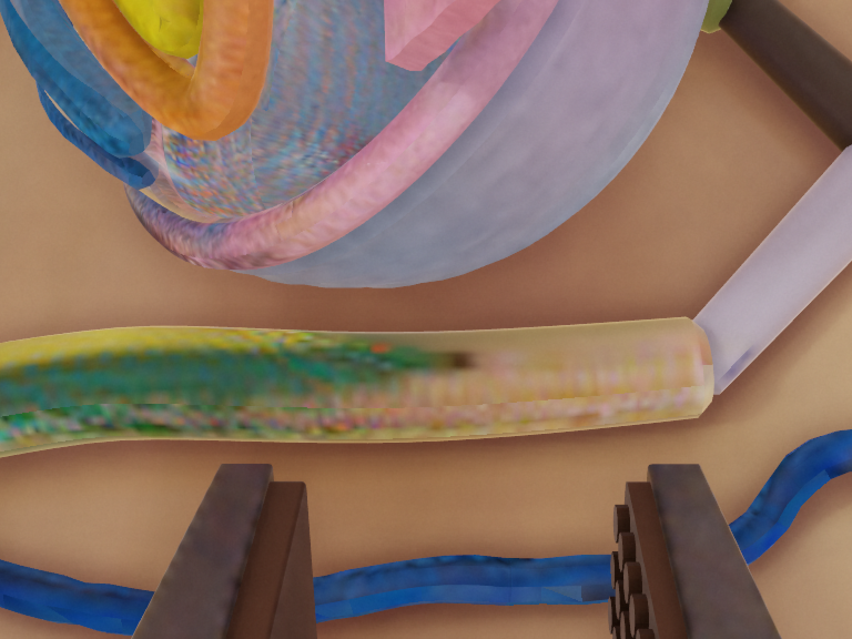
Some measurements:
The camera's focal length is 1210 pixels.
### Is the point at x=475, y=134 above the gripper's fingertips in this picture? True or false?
true

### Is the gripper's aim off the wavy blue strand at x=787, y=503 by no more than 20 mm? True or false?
false

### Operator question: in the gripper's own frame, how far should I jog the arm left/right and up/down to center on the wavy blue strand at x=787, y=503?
right 39 mm, down 17 mm

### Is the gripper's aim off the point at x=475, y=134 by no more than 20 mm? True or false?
false

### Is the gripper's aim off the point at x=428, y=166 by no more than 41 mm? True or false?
true

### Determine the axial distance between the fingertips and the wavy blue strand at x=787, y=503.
approx. 37 mm

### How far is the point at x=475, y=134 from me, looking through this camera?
approx. 117 mm

